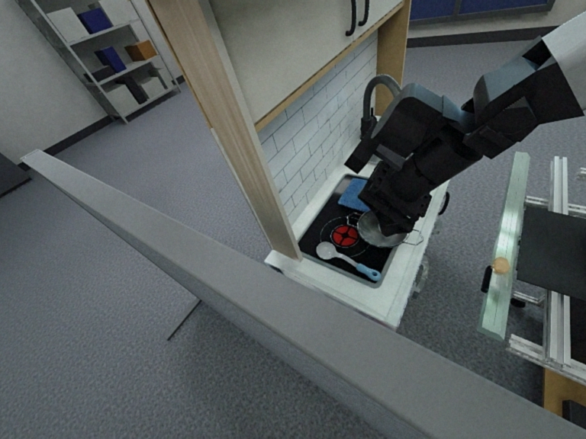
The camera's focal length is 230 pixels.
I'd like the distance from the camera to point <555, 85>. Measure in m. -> ~0.188 m
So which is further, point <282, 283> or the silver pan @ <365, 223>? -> the silver pan @ <365, 223>
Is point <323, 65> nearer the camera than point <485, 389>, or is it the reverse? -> point <485, 389>
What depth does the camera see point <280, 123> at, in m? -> ~0.420 m
